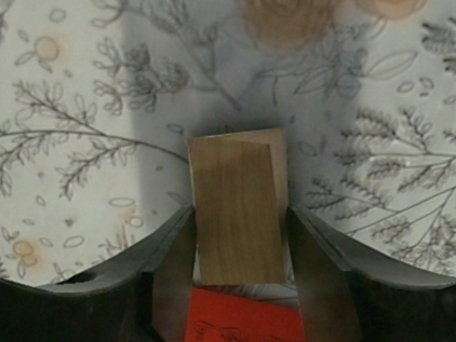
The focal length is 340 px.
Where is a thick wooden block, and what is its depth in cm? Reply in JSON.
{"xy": [235, 251], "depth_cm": 13.6}
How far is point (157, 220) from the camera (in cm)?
16.0
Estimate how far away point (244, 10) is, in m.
0.133
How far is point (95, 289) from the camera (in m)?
0.056
